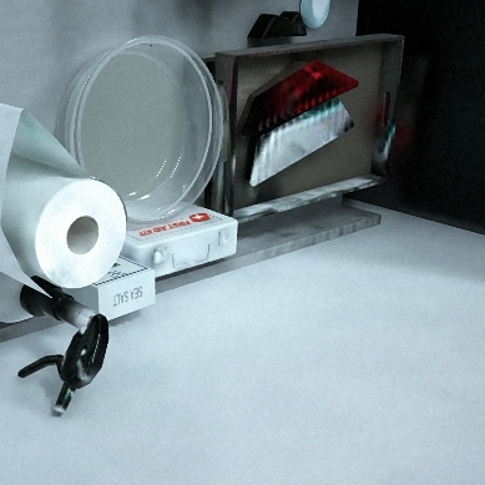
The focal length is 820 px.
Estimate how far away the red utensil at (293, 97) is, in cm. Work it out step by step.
Actual size ≈ 7.3 cm
Endpoints: (281, 71), (300, 112)
Size in the image = √((300 - 281)² + (112 - 71)²) = 45 px
Depth = focal length × actual size / size in the image = 820 × 7.3 / 45 = 133.0 cm
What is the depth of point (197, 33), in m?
1.241
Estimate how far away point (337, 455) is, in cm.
79.0
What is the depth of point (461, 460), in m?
0.786
